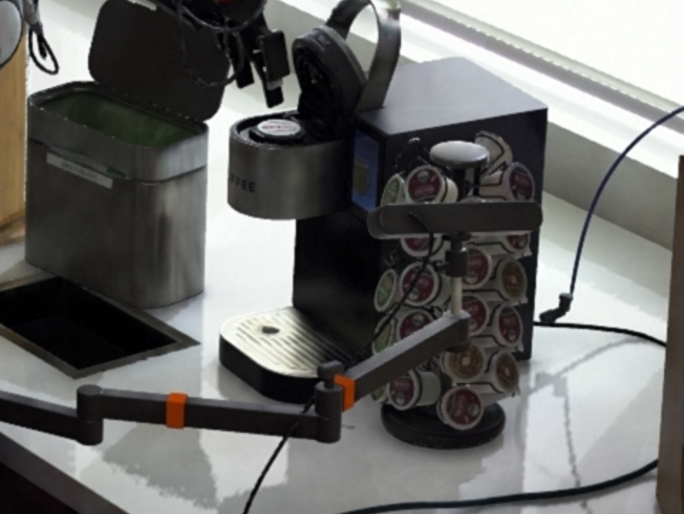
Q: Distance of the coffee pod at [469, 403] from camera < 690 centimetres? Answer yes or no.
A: Yes.
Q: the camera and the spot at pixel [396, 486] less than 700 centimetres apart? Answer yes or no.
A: Yes.
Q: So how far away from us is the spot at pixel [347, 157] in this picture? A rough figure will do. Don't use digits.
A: Four hundred thirty-two centimetres.
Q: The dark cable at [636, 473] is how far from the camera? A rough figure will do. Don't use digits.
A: Four hundred seventeen centimetres.
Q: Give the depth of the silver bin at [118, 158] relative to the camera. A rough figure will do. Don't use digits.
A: Four hundred fifty-one centimetres.
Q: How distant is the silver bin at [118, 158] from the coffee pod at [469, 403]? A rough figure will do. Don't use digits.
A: Sixty centimetres.
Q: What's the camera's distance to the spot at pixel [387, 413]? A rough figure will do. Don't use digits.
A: Four hundred twenty-seven centimetres.
